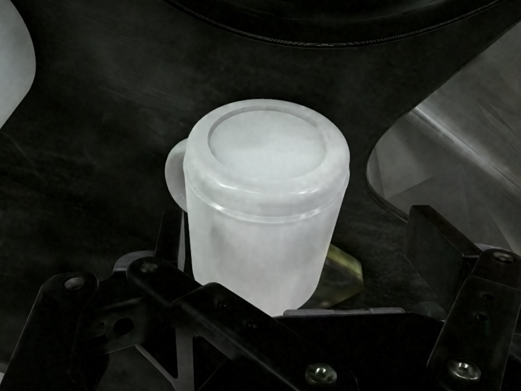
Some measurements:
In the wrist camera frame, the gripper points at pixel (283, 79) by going up.
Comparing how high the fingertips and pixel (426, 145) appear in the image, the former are lower.
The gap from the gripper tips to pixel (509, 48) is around 10.2 inches.
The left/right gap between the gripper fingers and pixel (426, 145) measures 5.4 inches right.
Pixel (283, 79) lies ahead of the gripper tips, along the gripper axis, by 1.6 inches.
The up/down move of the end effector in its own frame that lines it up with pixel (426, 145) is 0.7 inches down.
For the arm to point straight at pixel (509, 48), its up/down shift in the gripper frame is 2.1 inches up.
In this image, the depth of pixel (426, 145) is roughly 13.0 inches.
